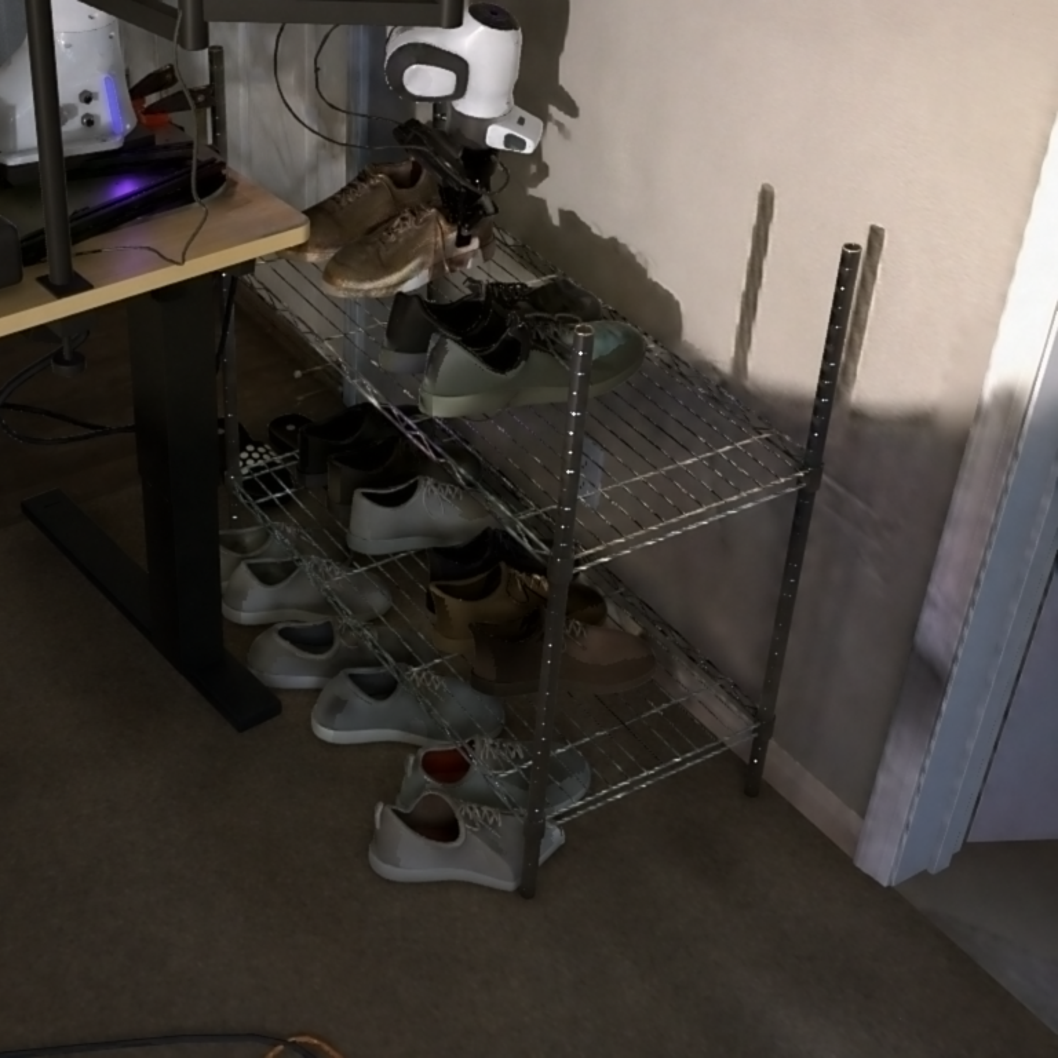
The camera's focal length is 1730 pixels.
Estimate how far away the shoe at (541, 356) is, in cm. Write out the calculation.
True size ≈ 30.8 cm
Endpoints: (420, 385), (640, 334)
Size in pixels = √((640 − 420)² + (385 − 334)²) = 226 px
Depth = focal length × true size ÷ size in pixels = 1730 × 30.8 ÷ 226 = 235.8 cm
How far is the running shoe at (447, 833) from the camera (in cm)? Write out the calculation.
True size ≈ 11.9 cm
Endpoints: (443, 880), (451, 796)
Size in pixels = √((451 − 443)² + (880 − 796)²) = 84 px
Depth = focal length × true size ÷ size in pixels = 1730 × 11.9 ÷ 84 = 245.1 cm
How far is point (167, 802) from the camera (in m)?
2.478
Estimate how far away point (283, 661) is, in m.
2.642
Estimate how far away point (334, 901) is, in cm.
233.4
